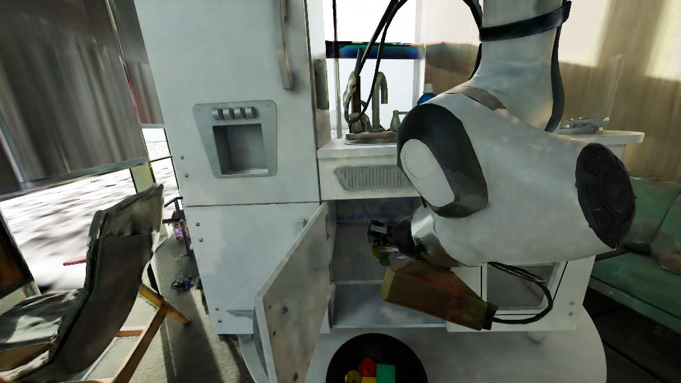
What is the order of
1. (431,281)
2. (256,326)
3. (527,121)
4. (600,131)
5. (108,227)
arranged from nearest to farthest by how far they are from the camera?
1. (527,121)
2. (256,326)
3. (431,281)
4. (600,131)
5. (108,227)

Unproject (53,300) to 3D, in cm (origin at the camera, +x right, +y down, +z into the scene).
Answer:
(-148.2, 56.5, 120.6)

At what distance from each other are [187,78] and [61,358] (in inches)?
46.14

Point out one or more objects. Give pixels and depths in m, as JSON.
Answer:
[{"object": "sink basin", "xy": [392, 142], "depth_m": 0.554}, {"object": "lounge chair", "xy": [48, 340], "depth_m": 0.987}]

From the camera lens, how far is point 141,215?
1.064 meters

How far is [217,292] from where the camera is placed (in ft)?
1.570

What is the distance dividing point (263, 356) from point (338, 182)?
26.0cm

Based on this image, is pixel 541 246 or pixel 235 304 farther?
pixel 235 304

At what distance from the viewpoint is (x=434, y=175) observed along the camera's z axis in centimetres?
20.1

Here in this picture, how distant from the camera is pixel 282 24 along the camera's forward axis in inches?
12.68

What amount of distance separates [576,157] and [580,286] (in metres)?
0.470

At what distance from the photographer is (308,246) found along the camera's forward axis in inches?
12.38

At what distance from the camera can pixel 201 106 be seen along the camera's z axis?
37.6cm

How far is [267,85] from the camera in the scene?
0.365 metres

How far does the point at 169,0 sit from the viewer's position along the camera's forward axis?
0.339 metres

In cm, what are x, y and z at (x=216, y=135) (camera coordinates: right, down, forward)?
(-21.0, -9.4, 39.5)

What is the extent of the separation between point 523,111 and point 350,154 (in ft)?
0.764

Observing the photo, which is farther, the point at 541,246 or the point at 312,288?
the point at 312,288
